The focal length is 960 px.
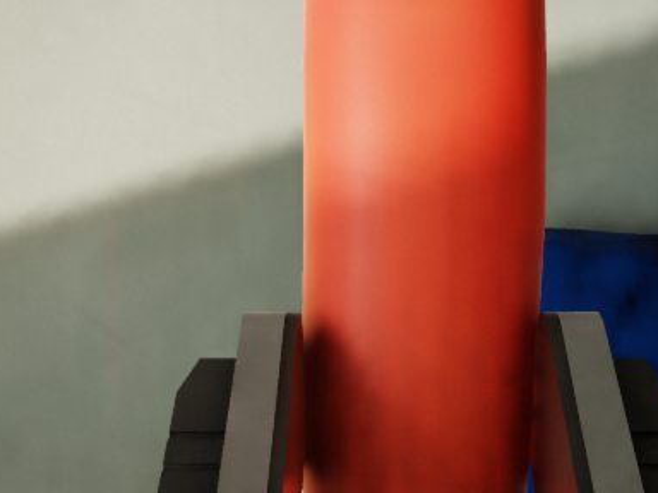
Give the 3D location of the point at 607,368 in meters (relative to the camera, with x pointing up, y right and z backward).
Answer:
(-0.014, 0.031, -0.106)

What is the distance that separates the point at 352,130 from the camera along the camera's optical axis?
11.1 centimetres

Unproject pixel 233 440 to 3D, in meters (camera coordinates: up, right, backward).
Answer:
(-0.020, -0.010, -0.101)

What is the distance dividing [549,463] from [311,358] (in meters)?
0.03

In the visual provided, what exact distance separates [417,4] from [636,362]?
49 mm

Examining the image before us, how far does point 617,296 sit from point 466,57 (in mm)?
127

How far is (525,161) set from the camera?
0.11m

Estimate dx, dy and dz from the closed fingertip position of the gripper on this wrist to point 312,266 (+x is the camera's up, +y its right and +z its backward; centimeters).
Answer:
(1.6, -1.3, -0.1)

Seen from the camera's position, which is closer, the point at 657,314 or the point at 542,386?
the point at 542,386

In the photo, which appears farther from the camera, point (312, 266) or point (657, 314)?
point (657, 314)

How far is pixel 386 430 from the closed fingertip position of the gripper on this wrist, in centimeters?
0.6

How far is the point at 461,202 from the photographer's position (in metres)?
0.11

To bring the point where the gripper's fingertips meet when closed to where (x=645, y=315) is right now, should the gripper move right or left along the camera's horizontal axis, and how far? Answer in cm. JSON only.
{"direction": "right", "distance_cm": 6.1}

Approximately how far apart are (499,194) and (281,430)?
0.04 m

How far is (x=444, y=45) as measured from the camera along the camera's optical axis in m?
0.11

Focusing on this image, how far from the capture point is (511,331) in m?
0.12

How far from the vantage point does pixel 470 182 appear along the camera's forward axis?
11.0 cm

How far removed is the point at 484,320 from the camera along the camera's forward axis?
113 millimetres

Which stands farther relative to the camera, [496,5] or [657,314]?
[657,314]

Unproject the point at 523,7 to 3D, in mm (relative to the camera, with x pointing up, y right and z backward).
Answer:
(28, 22, -110)

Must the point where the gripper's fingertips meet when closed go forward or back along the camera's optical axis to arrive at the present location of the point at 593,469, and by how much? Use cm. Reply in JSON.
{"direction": "back", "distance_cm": 2.1}

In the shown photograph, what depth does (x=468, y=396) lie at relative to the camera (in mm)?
114

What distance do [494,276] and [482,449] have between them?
2.1 centimetres

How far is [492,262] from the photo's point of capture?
112 millimetres

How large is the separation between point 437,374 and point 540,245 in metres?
0.02
